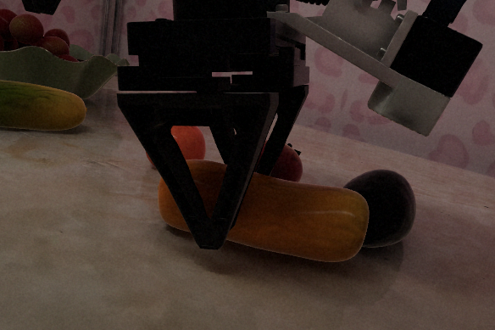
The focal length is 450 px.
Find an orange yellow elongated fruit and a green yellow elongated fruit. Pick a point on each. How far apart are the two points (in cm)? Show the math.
Orange yellow elongated fruit: pixel (324, 216), depth ~ 23.7 cm
Green yellow elongated fruit: pixel (35, 103), depth ~ 41.2 cm
Difference across the image ~ 25.1 cm
Depth difference = 41.2 - 23.7 = 17.5 cm
Total distance = sqrt(difference across the image**2 + depth difference**2) = sqrt(25.1**2 + 17.5**2) = 30.6 cm
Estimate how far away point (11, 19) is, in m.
0.575
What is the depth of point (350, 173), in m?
0.493
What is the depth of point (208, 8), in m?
0.202
